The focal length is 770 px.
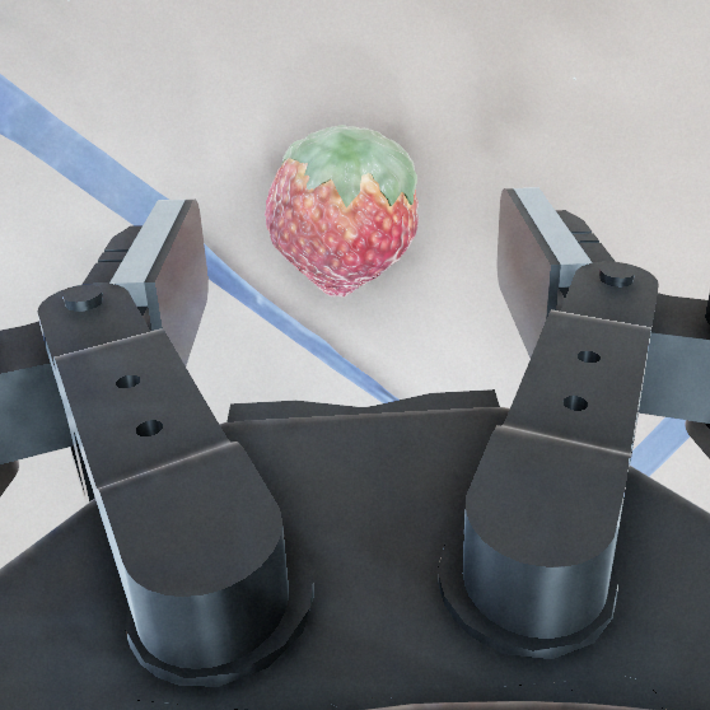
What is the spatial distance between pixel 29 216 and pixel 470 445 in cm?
13.4

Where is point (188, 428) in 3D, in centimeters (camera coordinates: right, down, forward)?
(-1.6, 0.7, 7.8)

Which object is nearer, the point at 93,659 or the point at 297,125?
the point at 93,659

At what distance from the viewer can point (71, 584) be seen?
2.77 inches

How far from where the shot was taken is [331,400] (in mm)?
202

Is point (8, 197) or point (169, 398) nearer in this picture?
point (169, 398)

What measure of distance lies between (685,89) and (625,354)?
11.5 centimetres

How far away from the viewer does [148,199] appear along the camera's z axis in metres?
0.177

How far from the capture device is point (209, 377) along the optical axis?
0.649 ft

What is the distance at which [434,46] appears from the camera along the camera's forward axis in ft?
0.538

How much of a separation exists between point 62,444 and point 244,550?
62 millimetres

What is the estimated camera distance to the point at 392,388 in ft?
0.662

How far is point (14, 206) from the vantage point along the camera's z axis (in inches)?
6.95

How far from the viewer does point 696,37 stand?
0.165 metres

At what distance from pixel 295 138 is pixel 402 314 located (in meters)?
0.051

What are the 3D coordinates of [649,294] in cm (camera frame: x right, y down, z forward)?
(4.2, -0.9, 10.6)

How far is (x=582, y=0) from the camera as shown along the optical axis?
161mm

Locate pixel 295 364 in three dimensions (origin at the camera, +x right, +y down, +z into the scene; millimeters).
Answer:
(-14, 2, 197)

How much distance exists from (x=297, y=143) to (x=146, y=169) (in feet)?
0.128
